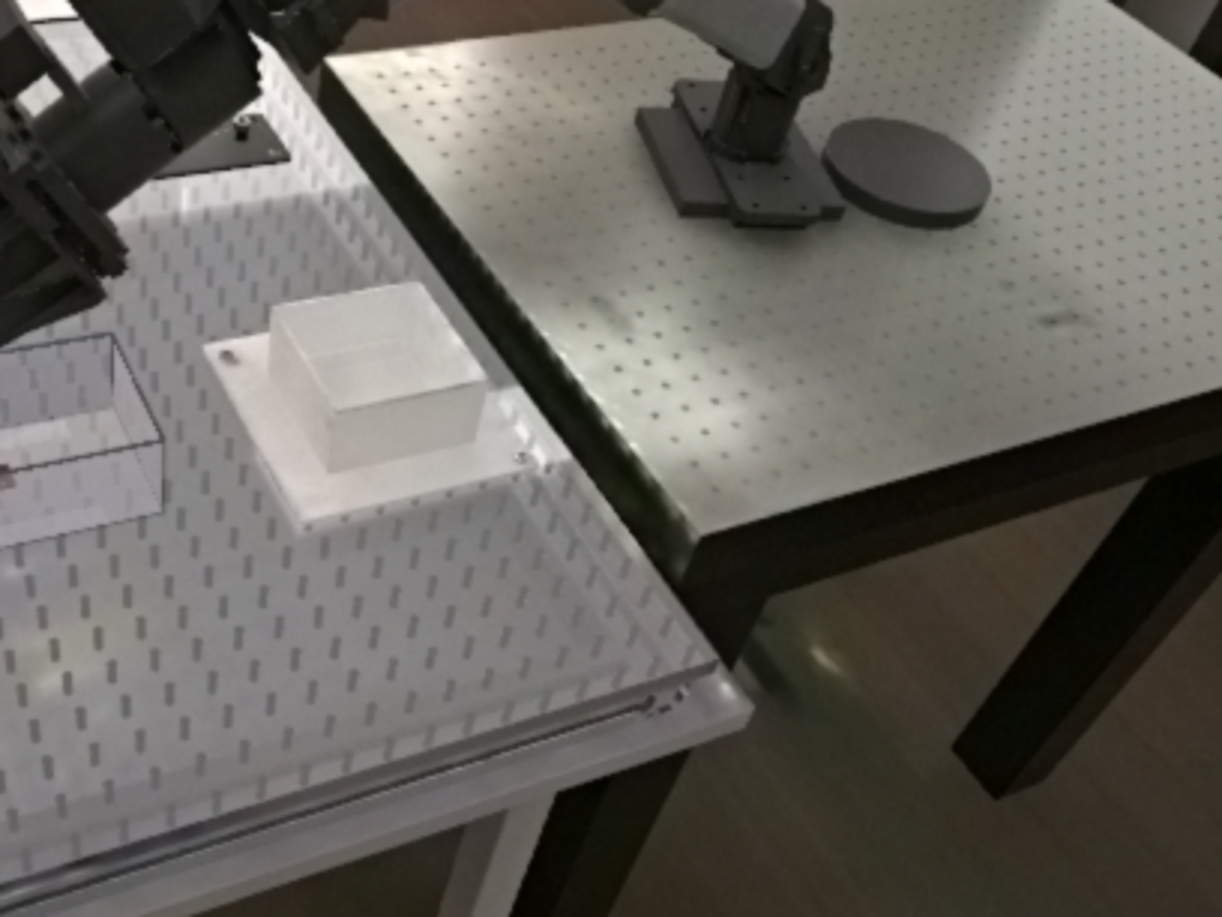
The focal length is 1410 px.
Width of the white square box at pixel (333, 391) please. Report lengths in centimetres. Use a full sentence.
From the image, the width of the white square box at pixel (333, 391) is estimated at 15.1 centimetres.
Estimate how far from the lens the white square box at pixel (333, 391) is. Report lengths in centimetres. Use a full sentence.
The camera sees the white square box at pixel (333, 391) at a depth of 94.4 centimetres.
